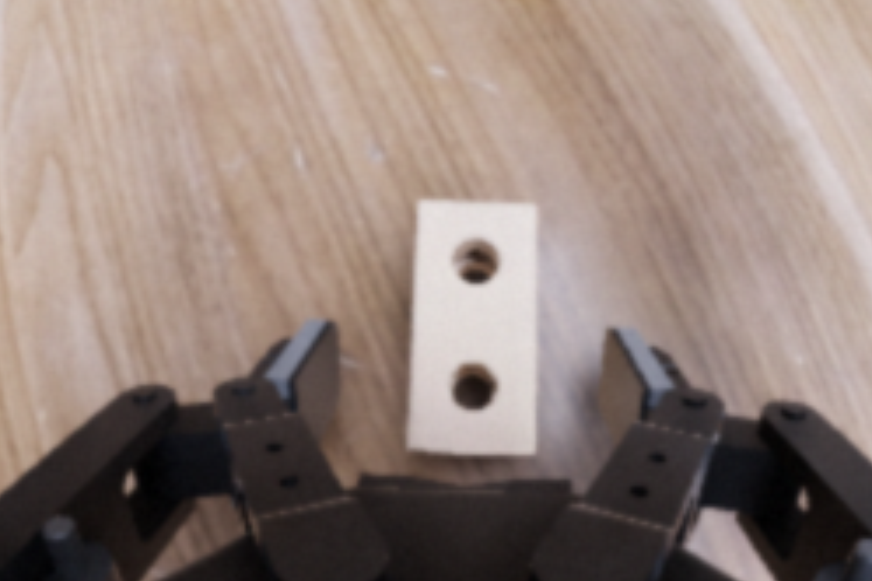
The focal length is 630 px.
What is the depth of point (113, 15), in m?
0.206
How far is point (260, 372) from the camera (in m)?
0.127
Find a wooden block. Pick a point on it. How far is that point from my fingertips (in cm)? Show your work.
Where the fingertips would meet: at (470, 361), depth ≈ 15.4 cm
Wooden block: at (439, 334), depth ≈ 14.8 cm
Ahead = object depth − fingertip depth = 14.8 − 15.4 = -0.6 cm
Right of the fingertips ≈ -0.7 cm
Down from the fingertips ≈ -0.7 cm
Distance = √(ahead² + right² + down²) = √((-0.6)² + (-0.7)² + (-0.7)²) = 1.2 cm
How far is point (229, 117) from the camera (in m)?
0.194
